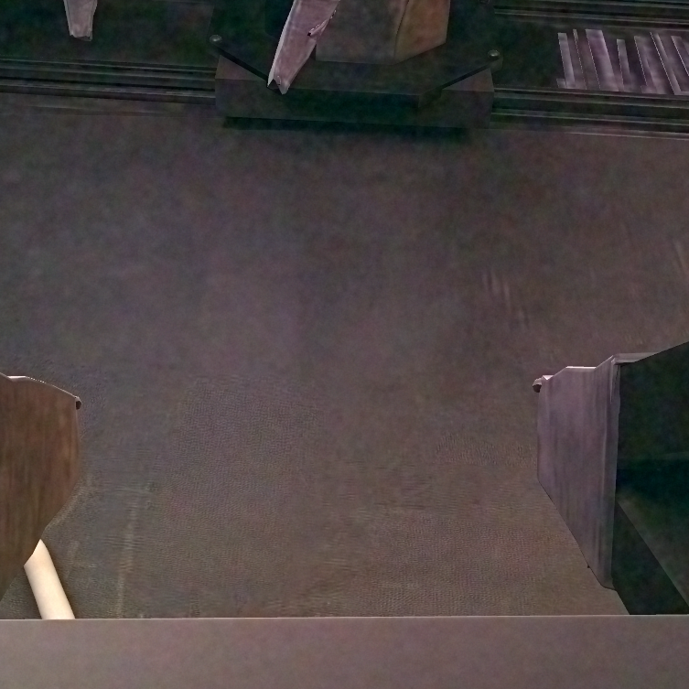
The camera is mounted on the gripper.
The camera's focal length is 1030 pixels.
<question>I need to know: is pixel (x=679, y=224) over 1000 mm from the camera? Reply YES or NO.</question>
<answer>NO</answer>
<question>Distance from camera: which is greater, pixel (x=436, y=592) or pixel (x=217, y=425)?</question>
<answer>Between pixel (x=436, y=592) and pixel (x=217, y=425), the greater distance from the camera belongs to pixel (x=217, y=425).</answer>
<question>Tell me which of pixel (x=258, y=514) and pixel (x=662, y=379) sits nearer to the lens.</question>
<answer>In the depth comparison of pixel (x=258, y=514) and pixel (x=662, y=379), the closer one is pixel (x=662, y=379).</answer>
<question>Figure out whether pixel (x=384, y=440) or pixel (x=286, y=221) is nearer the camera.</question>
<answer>Of pixel (x=286, y=221) and pixel (x=384, y=440), the lower depth value goes to pixel (x=384, y=440).</answer>
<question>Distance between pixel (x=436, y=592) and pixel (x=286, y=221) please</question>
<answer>The estimated distance from pixel (x=286, y=221) to pixel (x=436, y=592) is 276 mm.</answer>
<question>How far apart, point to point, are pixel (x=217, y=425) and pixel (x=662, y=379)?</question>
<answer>The estimated distance from pixel (x=662, y=379) to pixel (x=217, y=425) is 418 mm.</answer>
